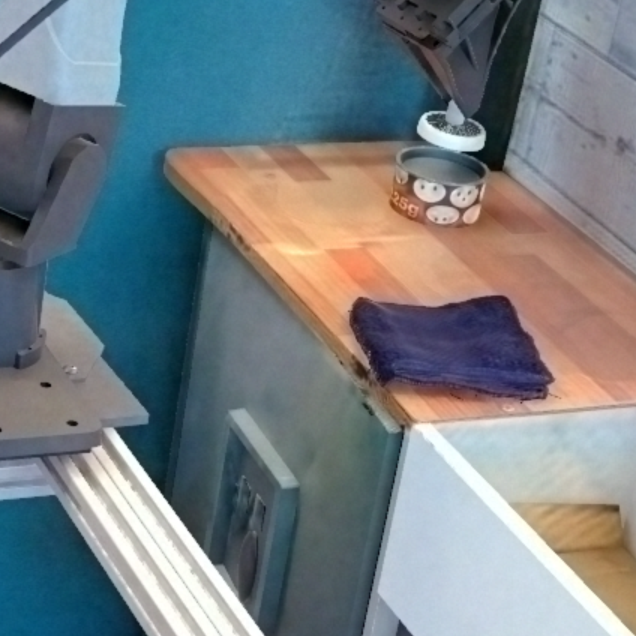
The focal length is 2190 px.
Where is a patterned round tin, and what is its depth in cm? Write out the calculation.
Location: (440, 180)
Edges: (393, 176), (482, 198)
Size in pixels = √((482 - 393)² + (198 - 176)²) = 92 px
Physical size ≈ 6.2 cm
Distance = focal length × physical size / size in pixels = 2190 × 6.2 / 92 = 147.6 cm
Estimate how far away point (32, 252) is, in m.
1.089
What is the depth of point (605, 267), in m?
1.446
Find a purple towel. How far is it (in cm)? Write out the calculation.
Location: (401, 339)
Edges: (361, 349), (537, 349)
Size in pixels = 537 - 361 = 176 px
Physical size ≈ 10.6 cm
Distance = focal length × physical size / size in pixels = 2190 × 10.6 / 176 = 131.9 cm
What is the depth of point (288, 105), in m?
1.548
